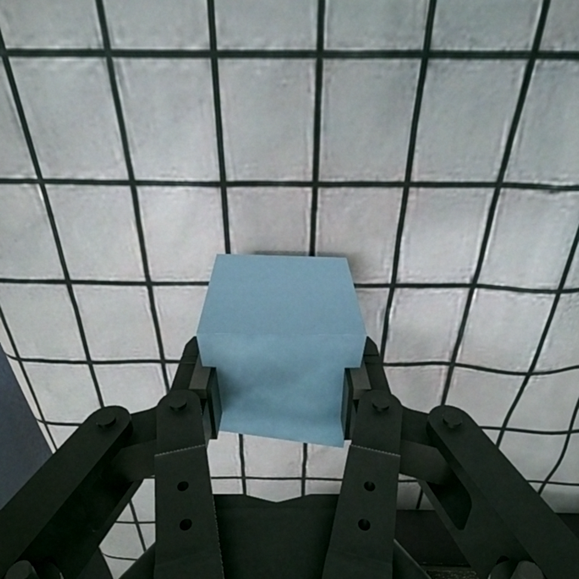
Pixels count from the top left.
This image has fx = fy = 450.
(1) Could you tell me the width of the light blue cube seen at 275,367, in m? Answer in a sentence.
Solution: The estimated width of the light blue cube seen at 275,367 is 0.051 metres.
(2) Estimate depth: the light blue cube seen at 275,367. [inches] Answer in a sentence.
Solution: Relative to the camera, the light blue cube seen at 275,367 sits at a depth of 5.5 inches.
